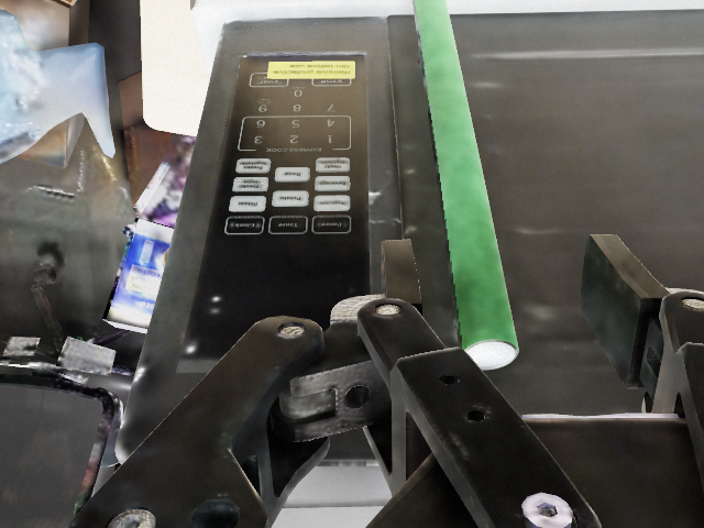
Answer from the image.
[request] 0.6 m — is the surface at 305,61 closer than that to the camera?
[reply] Yes.
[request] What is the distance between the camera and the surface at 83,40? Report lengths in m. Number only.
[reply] 1.505
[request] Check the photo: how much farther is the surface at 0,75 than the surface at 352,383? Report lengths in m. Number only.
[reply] 1.258
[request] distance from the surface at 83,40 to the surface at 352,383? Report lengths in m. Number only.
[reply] 1.610
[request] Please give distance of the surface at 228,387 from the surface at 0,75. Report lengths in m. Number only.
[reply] 1.524
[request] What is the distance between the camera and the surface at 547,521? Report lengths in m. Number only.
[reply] 0.071
